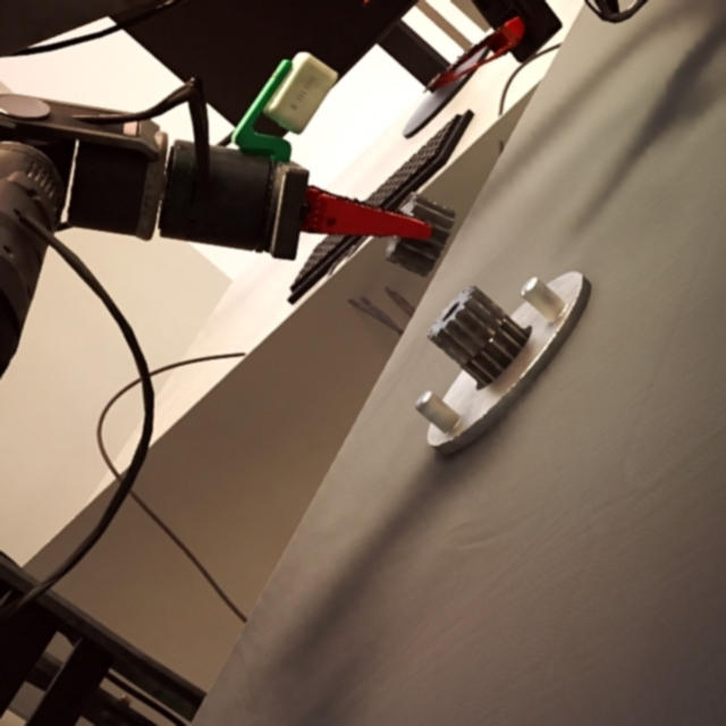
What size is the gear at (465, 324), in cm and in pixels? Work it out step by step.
Real size ≈ 4.2 cm
Edge pixels: (443, 351), (489, 298)
Apparent size = √((489 - 443)² + (351 - 298)²) = 70 px
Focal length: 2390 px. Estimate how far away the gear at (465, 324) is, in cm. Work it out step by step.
Distance = focal length × real size / apparent size = 2390 × 4.2 / 70 = 143.4 cm
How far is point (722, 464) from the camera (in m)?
1.021
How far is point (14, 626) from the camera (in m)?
1.805
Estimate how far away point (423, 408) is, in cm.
141.6
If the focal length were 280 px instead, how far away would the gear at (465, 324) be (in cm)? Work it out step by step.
Distance = focal length × real size / apparent size = 280 × 4.2 / 70 = 16.8 cm
